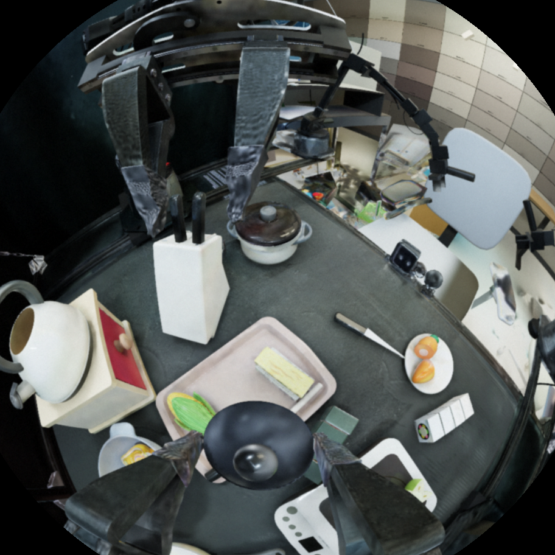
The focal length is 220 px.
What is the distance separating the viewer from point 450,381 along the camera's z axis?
0.26 meters

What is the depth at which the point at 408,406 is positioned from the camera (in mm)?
247

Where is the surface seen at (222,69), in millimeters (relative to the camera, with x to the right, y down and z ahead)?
(-31, -117, 84)

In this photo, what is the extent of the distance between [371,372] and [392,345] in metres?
0.06

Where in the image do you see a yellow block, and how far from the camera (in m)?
(269,364), 0.259 m

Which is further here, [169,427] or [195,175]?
[195,175]

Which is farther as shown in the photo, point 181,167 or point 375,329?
point 181,167

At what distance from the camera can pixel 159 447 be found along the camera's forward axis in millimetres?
185

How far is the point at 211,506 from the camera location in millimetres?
169

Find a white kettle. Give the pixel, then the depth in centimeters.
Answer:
(67, 349), 14.5 centimeters

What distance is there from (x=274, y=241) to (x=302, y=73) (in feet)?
0.84

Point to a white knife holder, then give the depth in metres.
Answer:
[179,289], 0.260 metres

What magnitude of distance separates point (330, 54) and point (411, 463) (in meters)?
0.38

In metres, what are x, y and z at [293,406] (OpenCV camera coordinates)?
(0.021, 0.167, 0.256)

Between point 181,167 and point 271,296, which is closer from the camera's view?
point 271,296

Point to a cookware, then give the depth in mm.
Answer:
[265,221], 357 mm

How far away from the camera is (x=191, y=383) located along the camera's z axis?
10.64 inches

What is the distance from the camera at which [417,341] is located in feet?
0.97

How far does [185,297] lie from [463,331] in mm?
474

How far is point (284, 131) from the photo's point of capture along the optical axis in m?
0.70

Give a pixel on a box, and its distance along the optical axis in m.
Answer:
(111,394), 0.184 m

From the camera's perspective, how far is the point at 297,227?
0.36m
